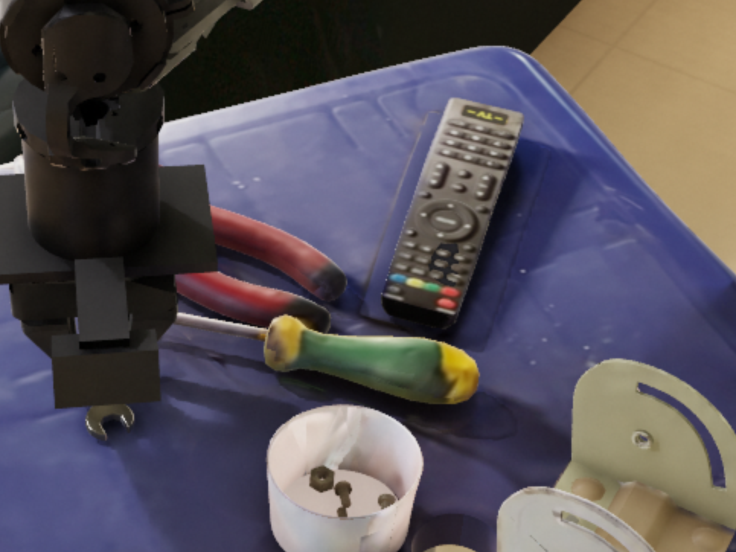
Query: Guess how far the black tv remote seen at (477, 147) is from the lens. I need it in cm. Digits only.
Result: 101.6
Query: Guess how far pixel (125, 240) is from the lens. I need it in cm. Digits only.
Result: 80.5
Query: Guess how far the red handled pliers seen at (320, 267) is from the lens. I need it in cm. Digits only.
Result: 93.9
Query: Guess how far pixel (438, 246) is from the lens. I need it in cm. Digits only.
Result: 95.9
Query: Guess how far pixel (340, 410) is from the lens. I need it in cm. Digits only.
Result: 83.9
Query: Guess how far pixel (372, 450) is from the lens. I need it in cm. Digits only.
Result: 85.0
